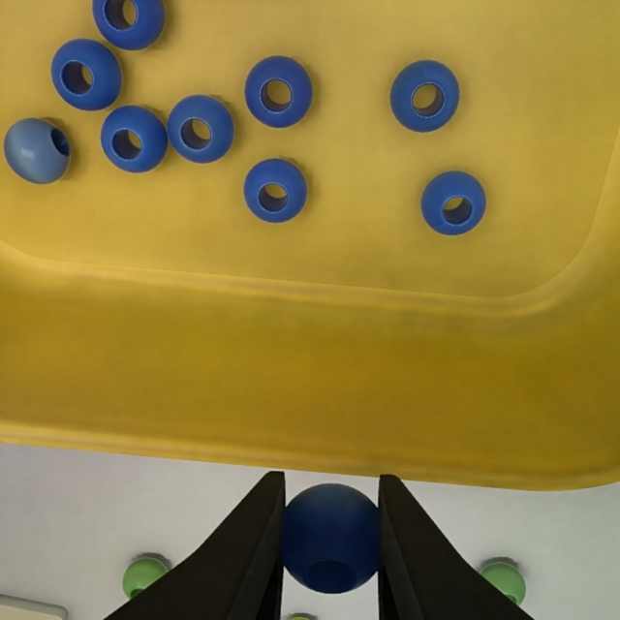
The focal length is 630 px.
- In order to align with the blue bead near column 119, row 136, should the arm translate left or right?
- left
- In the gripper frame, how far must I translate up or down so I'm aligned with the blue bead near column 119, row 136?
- up: 1.8 in
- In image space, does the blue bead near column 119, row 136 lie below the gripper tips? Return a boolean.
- false
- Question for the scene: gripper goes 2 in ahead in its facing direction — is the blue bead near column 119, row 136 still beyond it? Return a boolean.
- true
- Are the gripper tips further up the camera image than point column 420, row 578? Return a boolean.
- true
